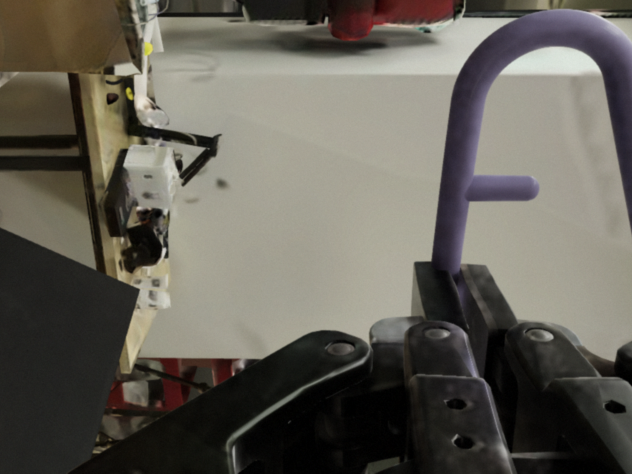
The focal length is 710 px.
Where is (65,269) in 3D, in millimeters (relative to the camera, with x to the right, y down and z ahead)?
(-337, 44, 951)

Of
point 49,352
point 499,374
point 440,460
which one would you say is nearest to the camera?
point 440,460

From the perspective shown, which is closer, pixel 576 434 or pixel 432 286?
pixel 576 434

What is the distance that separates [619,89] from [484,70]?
0.089ft

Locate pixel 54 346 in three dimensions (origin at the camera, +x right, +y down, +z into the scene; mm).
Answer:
(-321, 135, 866)

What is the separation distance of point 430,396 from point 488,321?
4.3cm

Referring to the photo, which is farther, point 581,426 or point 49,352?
point 49,352

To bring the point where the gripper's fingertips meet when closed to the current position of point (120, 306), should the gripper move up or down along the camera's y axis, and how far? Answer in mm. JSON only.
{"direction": "down", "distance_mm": 79}

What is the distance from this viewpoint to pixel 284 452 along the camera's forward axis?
12.3cm

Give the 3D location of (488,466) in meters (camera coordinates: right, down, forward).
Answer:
(0.021, 0.028, 0.088)

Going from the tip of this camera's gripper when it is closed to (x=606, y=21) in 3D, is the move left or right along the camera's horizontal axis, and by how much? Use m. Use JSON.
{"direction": "right", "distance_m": 0.023}

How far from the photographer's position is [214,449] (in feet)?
0.321

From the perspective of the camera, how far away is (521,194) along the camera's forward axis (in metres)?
0.154

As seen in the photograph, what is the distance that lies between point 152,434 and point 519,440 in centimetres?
6.3

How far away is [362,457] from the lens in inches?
5.02

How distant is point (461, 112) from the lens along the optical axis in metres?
0.143

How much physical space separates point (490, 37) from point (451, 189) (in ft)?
0.108

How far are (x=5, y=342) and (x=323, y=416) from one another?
0.795 meters

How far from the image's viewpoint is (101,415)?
0.843 m

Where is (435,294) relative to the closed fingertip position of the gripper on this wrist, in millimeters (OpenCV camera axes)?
(-6, -4, -23)

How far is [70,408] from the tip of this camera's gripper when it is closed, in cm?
74.7

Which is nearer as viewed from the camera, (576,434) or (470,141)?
(576,434)

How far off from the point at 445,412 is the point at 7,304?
0.866 meters

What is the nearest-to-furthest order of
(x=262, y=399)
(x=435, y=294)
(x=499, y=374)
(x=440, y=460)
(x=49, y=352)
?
1. (x=440, y=460)
2. (x=262, y=399)
3. (x=499, y=374)
4. (x=435, y=294)
5. (x=49, y=352)

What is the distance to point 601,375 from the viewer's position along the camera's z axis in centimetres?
12.9

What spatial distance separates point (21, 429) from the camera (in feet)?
2.554

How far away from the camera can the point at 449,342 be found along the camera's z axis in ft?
0.414
